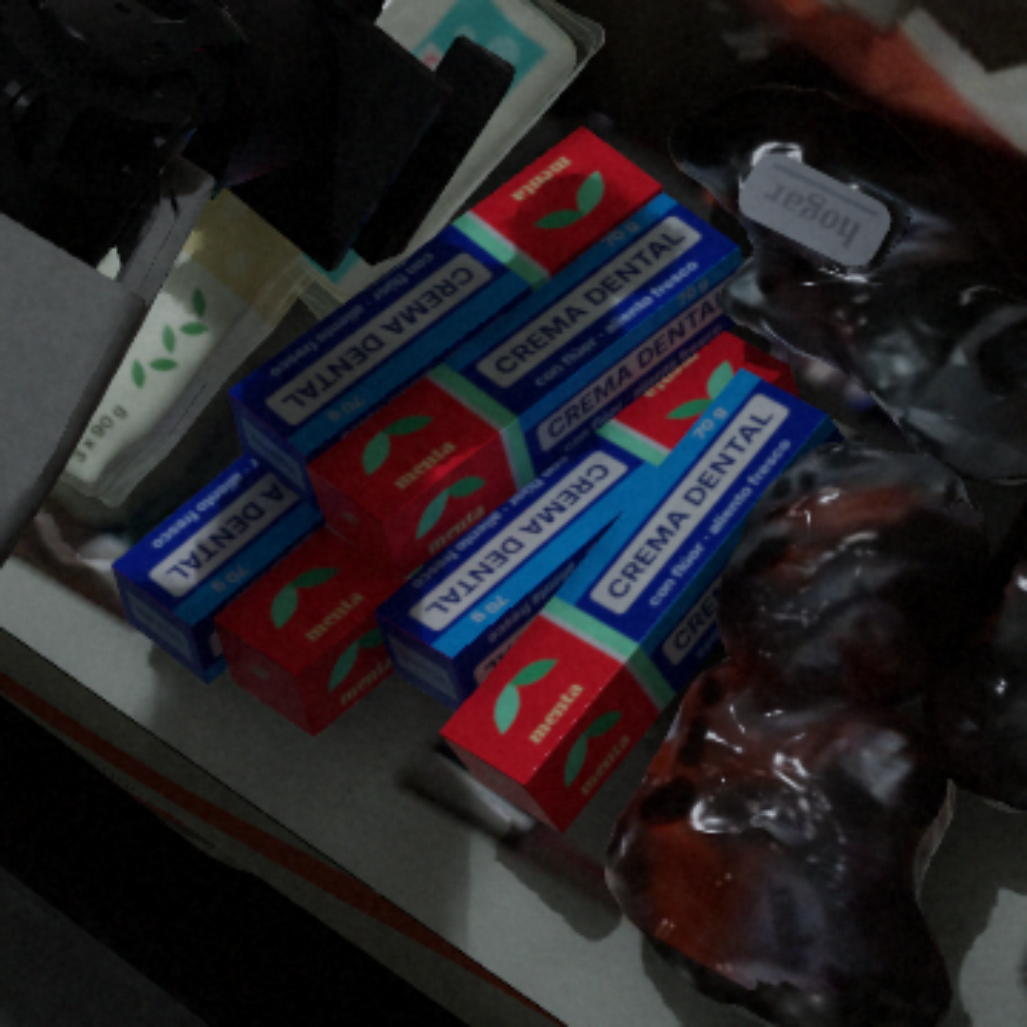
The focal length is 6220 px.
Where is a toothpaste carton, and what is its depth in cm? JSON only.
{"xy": [597, 369], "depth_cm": 183.5}
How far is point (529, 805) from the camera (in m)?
1.803
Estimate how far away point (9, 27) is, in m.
1.606
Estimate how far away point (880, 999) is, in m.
1.778
